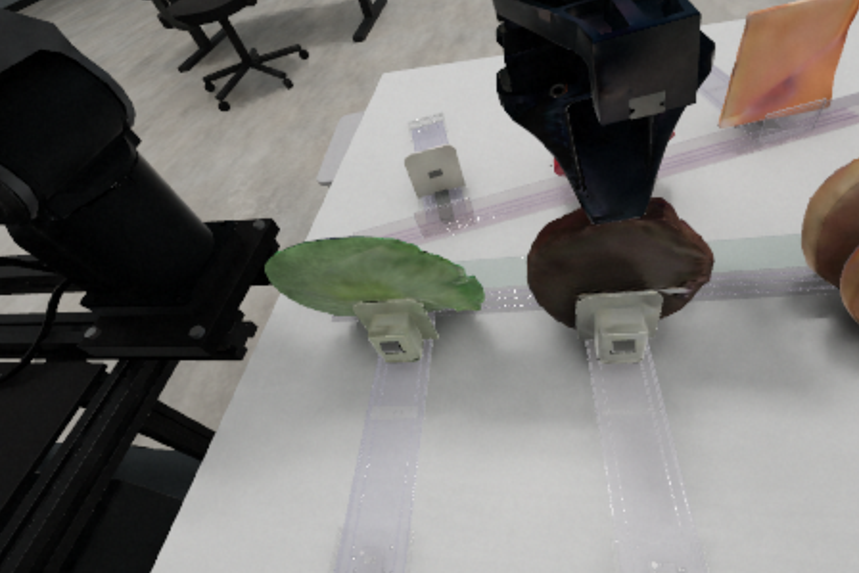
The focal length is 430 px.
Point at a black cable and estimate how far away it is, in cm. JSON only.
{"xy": [52, 315], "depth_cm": 35.2}
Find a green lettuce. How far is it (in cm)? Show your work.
Position in the image: (344, 276)
Edge pixels: (268, 279), (465, 271)
Span in pixels = √((465 - 268)² + (279 - 271)²) = 197 px
Actual span ≈ 10.6 cm
Distance = focal length × actual span / span in pixels = 430 × 10.6 / 197 = 23.1 cm
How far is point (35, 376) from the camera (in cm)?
36.3
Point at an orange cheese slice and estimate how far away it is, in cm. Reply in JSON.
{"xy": [766, 79], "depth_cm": 31.0}
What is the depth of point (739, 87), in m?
0.31
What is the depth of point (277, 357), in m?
0.29
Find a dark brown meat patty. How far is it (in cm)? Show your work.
Position in the image: (568, 246)
Edge pixels: (527, 276), (712, 251)
Span in pixels = √((712 - 527)² + (276 - 251)²) = 187 px
Actual span ≈ 8.5 cm
Distance = focal length × actual span / span in pixels = 430 × 8.5 / 187 = 19.5 cm
